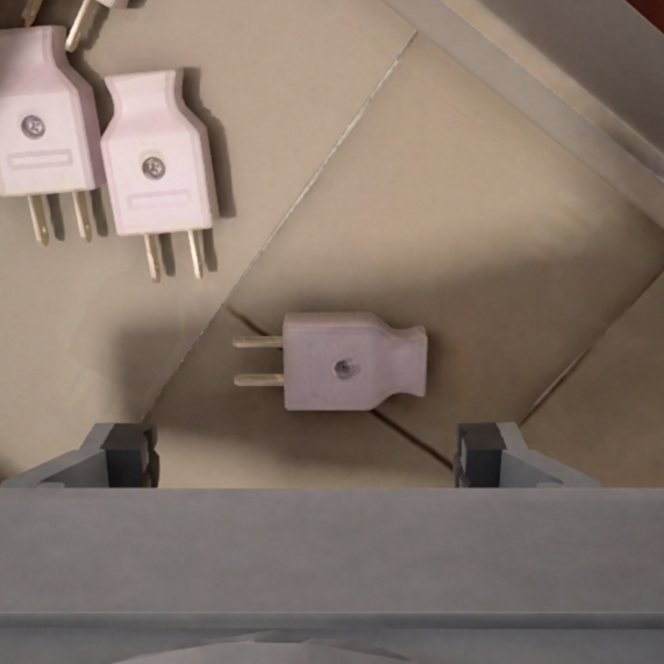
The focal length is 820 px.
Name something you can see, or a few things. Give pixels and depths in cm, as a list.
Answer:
- pink plug (312,376): 24.4 cm

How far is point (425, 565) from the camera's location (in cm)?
13.2

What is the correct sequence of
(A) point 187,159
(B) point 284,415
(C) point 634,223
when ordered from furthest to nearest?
(B) point 284,415
(C) point 634,223
(A) point 187,159

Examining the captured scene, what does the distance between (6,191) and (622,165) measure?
15.8 centimetres

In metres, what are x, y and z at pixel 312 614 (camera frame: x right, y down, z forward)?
(-0.003, 0.042, 0.122)

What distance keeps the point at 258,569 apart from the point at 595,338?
15.9cm

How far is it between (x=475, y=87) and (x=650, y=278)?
79 mm

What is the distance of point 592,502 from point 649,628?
0.100ft

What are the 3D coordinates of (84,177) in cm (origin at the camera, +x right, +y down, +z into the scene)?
(-6.7, -4.2, 22.1)

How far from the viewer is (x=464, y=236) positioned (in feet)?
0.800

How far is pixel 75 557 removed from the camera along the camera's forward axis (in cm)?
13.4

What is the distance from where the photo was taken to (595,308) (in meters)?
0.251

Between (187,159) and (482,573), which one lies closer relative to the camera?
(482,573)

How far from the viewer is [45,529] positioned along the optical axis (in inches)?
5.57

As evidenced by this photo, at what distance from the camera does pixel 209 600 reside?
124 mm

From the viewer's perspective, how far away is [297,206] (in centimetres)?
24.1

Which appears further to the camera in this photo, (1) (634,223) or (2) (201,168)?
(1) (634,223)

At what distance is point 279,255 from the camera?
246 mm
